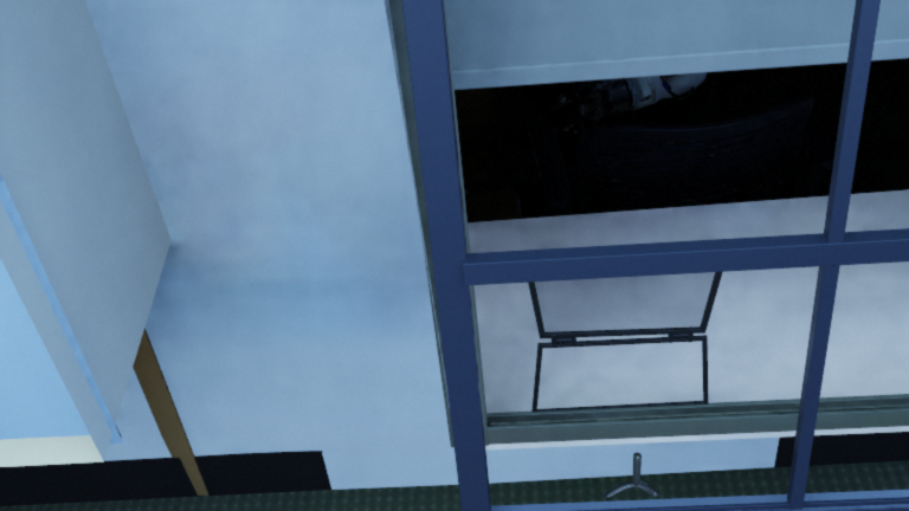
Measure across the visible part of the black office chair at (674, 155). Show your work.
Actual size ≈ 58.8 cm
Opposite edges: (539, 174), (828, 135)
Apparent size = √((828 - 539)² + (174 - 135)²) = 292 px
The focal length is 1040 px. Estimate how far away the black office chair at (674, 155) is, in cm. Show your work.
Distance from the camera = focal length · actual size / apparent size = 1040 · 58.8 / 292 = 209.4 cm
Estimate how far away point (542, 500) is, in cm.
232.6
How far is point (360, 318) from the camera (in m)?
2.041
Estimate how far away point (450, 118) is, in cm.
99.9
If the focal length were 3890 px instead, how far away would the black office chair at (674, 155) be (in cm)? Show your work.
Distance from the camera = focal length · actual size / apparent size = 3890 · 58.8 / 292 = 783.3 cm
